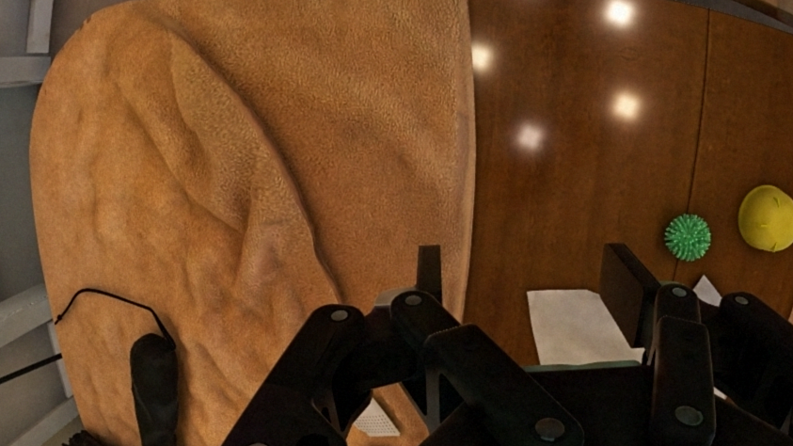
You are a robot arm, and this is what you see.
Taken left-right from the claw, the yellow spiked dome at (767, 228) is located 24.8 cm to the right.
Ignoring sideways offset, the green spiky ball is ahead of the fingertips along the gripper's axis by 16.6 cm.
To line the gripper up with pixel (568, 133), it should move 8.0 cm to the right and 1.4 cm up.
I need to move sideways to line up with the green spiky ball, and the move is 17.9 cm to the right.
The gripper is lined up with pixel (583, 333) once it moves 10.5 cm to the right and 16.0 cm down.
I need to move sideways to line up with pixel (562, 183), and the move is 7.6 cm to the right.
